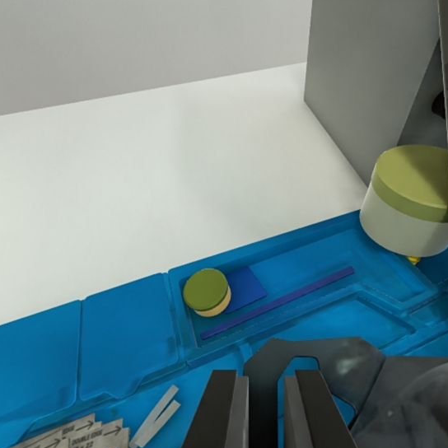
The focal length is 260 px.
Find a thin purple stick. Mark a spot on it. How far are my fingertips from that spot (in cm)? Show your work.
Where the fingertips would meet: pixel (265, 423), depth ≈ 6.9 cm
Thin purple stick: pixel (287, 300), depth ≈ 13.9 cm
Ahead = object depth − fingertip depth = 13.9 − 6.9 = 7.0 cm
Right of the fingertips ≈ 1.3 cm
Down from the fingertips ≈ -1.5 cm
Straight-line distance = √(ahead² + right² + down²) = √(7.0² + 1.3² + (-1.5)²) = 7.3 cm
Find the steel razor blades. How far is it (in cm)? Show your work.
Position in the image: (117, 436)
Edges: (70, 445), (129, 445)
Size in pixels = 129 − 70 = 59 px
Actual size ≈ 2.4 cm
Distance = focal length × actual size ÷ size in pixels = 260 × 2.4 ÷ 59 = 10.6 cm
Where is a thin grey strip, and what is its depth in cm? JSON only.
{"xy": [168, 394], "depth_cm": 11.2}
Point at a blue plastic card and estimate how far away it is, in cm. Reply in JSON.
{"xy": [240, 292], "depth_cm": 14.3}
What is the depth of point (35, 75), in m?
0.888
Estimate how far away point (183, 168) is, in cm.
23.1
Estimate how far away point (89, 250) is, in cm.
17.2
